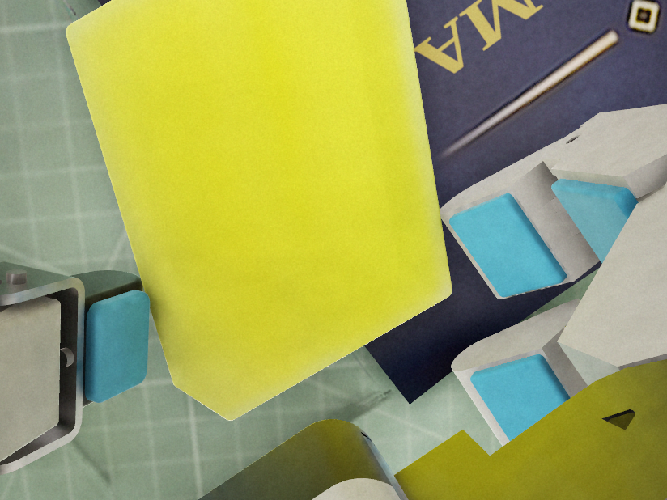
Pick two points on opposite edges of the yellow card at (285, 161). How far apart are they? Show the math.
Actual size: about 7.0 cm
Edges: (120, 212), (424, 119)
Size in pixels = sqrt((424 - 120)^2 + (212 - 119)^2) = 318 px
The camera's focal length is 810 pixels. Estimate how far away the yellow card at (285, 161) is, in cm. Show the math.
Distance = focal length * actual size / size in pixels = 810 * 7.0 / 318 = 17.8 cm
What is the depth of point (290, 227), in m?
0.181
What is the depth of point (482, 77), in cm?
21.4
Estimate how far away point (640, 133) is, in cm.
13.4
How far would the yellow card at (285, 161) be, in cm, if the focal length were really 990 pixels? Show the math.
Distance = focal length * actual size / size in pixels = 990 * 7.0 / 318 = 21.8 cm
